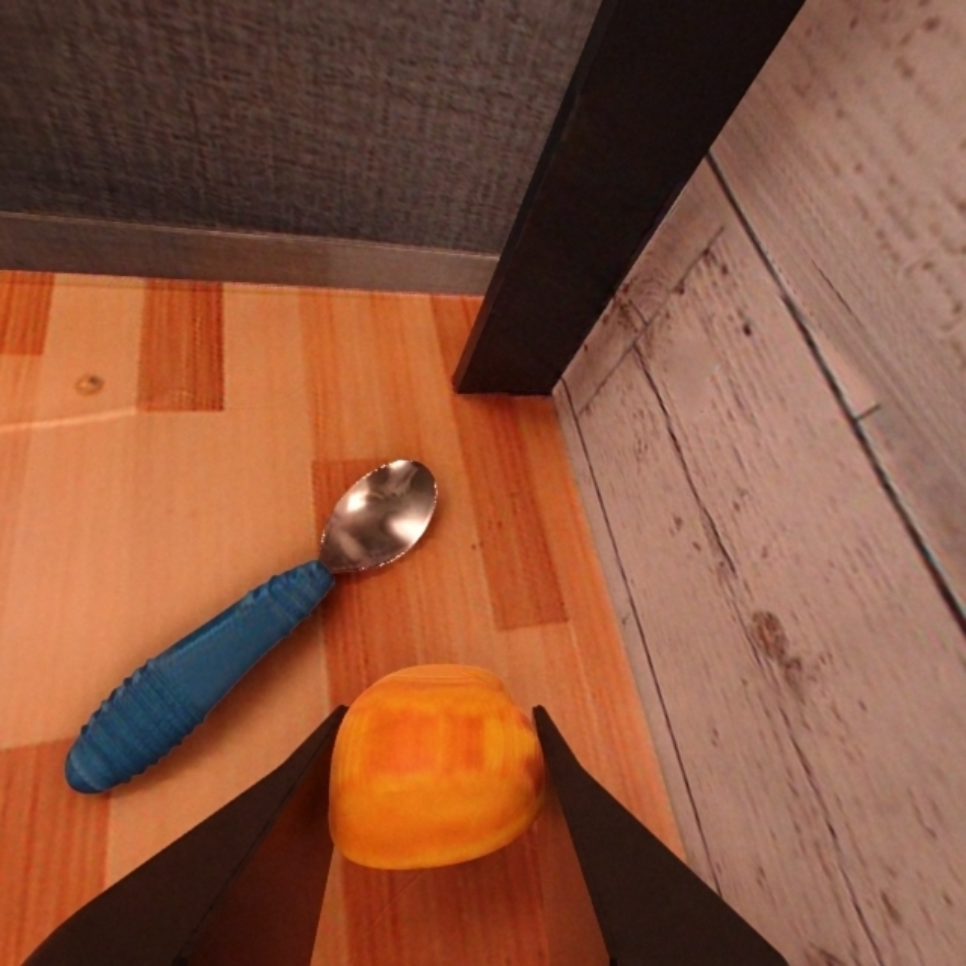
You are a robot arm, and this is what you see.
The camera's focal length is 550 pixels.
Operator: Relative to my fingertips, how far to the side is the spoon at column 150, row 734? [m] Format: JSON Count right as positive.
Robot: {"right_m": -0.081}
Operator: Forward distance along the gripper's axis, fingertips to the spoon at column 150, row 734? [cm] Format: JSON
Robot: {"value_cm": 1.2}
